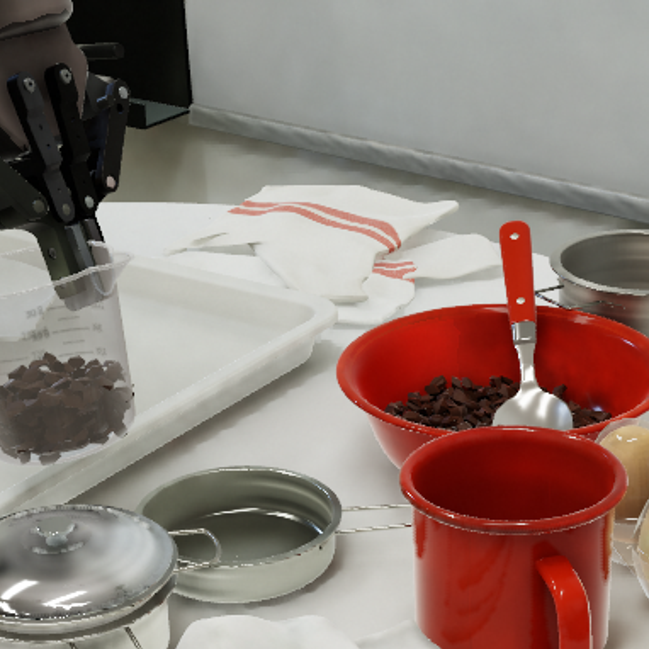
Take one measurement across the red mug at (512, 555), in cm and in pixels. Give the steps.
Actual size ≈ 8.0 cm
Edge pixels: (412, 555), (611, 555)
Apparent size = 611 − 412 = 199 px
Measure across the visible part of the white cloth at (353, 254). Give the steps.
Actual size ≈ 21.4 cm
Edge pixels: (166, 254), (497, 254)
Apparent size = 497 − 166 = 331 px
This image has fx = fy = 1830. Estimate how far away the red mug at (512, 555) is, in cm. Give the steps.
Depth = focal length × actual size / apparent size = 1830 × 8.0 / 199 = 73.6 cm
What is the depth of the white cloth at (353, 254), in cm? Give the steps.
Depth = focal length × actual size / apparent size = 1830 × 21.4 / 331 = 118.3 cm
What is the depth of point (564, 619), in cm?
69.6
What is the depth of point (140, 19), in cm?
210.7
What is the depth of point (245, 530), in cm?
86.6
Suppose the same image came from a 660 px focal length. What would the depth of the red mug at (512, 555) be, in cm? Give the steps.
Depth = focal length × actual size / apparent size = 660 × 8.0 / 199 = 26.5 cm
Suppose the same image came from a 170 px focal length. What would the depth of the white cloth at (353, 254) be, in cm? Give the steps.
Depth = focal length × actual size / apparent size = 170 × 21.4 / 331 = 11.0 cm
